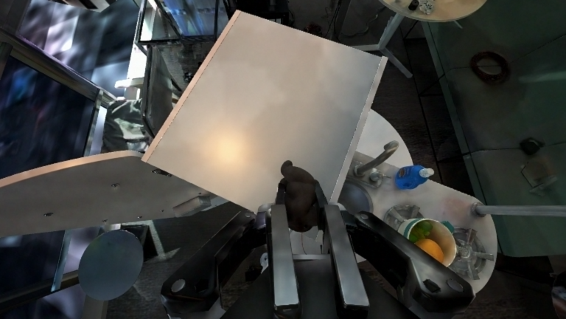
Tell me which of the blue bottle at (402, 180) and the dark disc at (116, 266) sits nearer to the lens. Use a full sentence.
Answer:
Of the two, the blue bottle at (402, 180) and the dark disc at (116, 266), the one nearest the camera is the blue bottle.
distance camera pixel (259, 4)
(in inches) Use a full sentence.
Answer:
The distance between the lens and pixel (259, 4) is 54.6 in.
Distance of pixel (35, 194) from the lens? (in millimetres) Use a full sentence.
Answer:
In camera coordinates, pixel (35, 194) has a depth of 215 mm.
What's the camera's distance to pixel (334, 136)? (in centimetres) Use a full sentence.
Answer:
Pixel (334, 136) lies at roughly 24.4 cm from the camera.
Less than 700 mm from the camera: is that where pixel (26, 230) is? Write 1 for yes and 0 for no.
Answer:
1
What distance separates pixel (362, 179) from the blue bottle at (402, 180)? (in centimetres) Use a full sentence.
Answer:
Between pixel (362, 179) and the blue bottle at (402, 180), the distance is 11.2 cm.
